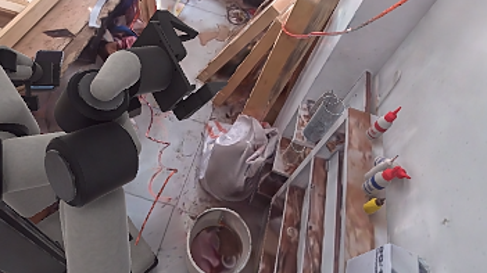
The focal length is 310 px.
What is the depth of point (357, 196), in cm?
80.8
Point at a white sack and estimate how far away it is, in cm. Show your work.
Pixel: (222, 161)
Endpoints: (241, 113), (241, 200)
Size in pixels = 200 − 113 = 87 px
Physical size ≈ 48.6 cm
Depth = focal length × physical size ÷ size in pixels = 310 × 48.6 ÷ 87 = 173.2 cm
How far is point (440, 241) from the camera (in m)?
0.596
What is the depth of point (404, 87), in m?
0.915
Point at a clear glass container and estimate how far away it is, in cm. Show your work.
Pixel: (317, 121)
Endpoints: (309, 141), (338, 98)
Size in pixels = √((338 − 309)² + (141 − 98)²) = 52 px
Physical size ≈ 20.3 cm
Depth = focal length × physical size ÷ size in pixels = 310 × 20.3 ÷ 52 = 121.0 cm
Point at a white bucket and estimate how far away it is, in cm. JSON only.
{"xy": [208, 258], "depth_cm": 143.3}
